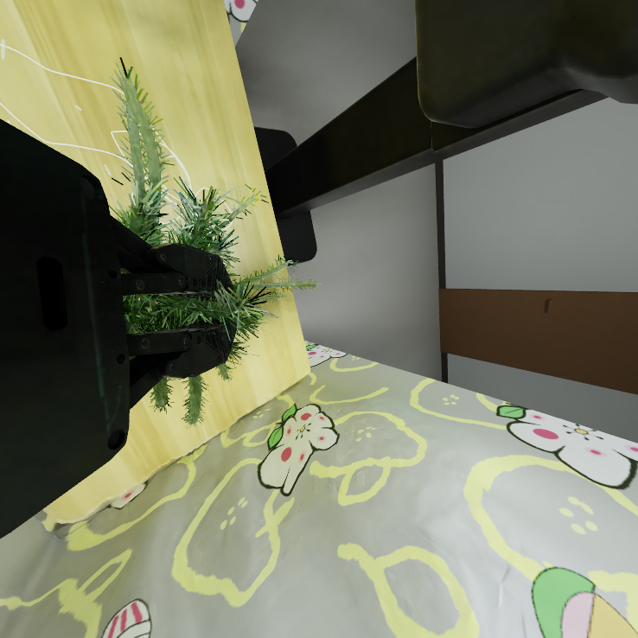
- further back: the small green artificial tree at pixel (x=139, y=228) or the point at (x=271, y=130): The point at (x=271, y=130).
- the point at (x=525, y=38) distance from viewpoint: 0.208 metres.
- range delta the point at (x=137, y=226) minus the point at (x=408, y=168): -0.438 metres.
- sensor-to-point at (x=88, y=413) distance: 0.059 metres.
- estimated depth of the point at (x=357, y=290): 1.968 metres.
